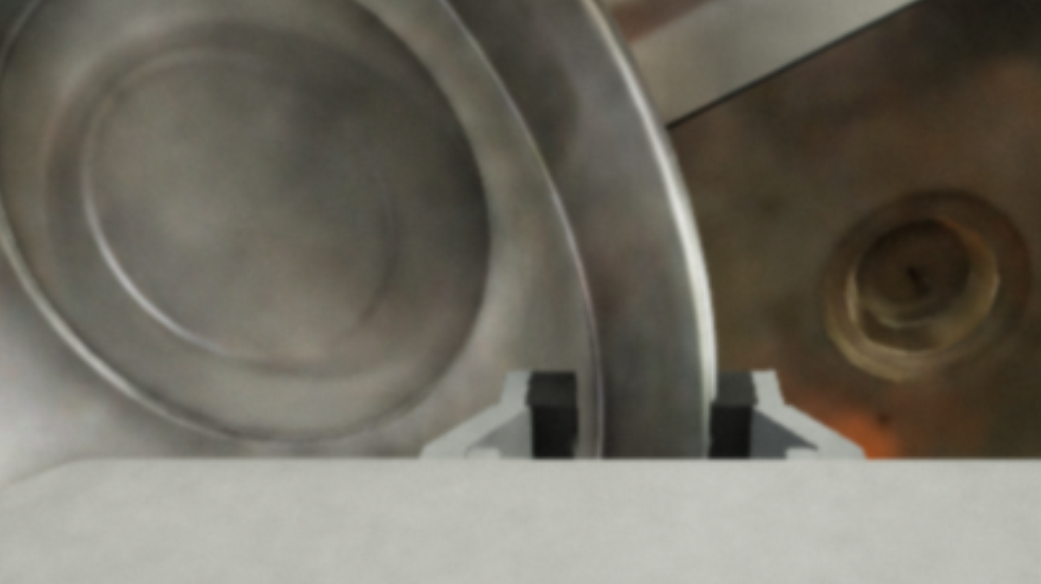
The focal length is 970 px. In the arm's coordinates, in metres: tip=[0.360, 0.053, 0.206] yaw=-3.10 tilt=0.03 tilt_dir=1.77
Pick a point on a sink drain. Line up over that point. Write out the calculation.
Sink drain: pixel (907, 302)
Spot straight below the gripper: (631, 80)
Offset right in the image ≈ 0.162 m
Offset up in the image ≈ -0.139 m
Image right, in the arm's axes = (cos(yaw), sin(yaw)) = (cos(-3.10), sin(-3.10)) = (-0.999, -0.042)
Image up, in the arm's axes = (-sin(yaw), cos(yaw)) = (0.042, -0.999)
Move = offset right × image right + offset up × image up = 0.162 × (-0.999, -0.042) + (-0.139) × (0.042, -0.999) = (-0.168, 0.132) m
Goal = tip + move = (0.360, 0.053) + (-0.168, 0.132) = (0.192, 0.185) m
Distance to move = √((-0.168)² + 0.132²) = 0.214 m
Lined up before moving (within 0.02 m)? 0.214 ≥ 0.02, so no
